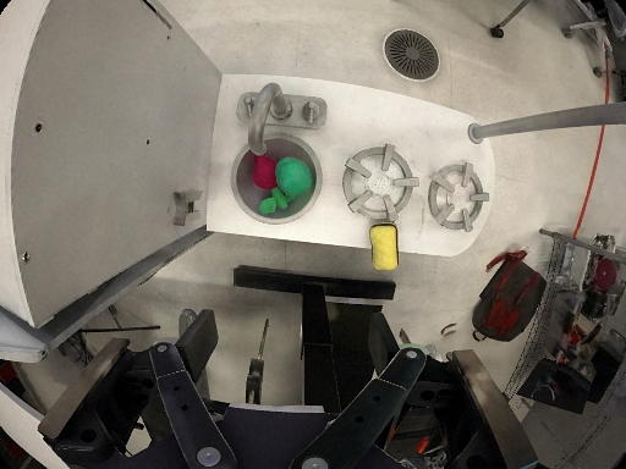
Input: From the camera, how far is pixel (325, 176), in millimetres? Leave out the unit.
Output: 460
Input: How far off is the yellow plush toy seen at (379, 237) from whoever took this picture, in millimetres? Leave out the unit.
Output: 440
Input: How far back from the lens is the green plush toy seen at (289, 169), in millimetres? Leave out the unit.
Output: 432
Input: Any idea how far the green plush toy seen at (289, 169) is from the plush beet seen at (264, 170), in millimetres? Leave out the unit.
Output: 54
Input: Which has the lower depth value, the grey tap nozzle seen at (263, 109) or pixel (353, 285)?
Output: grey tap nozzle seen at (263, 109)
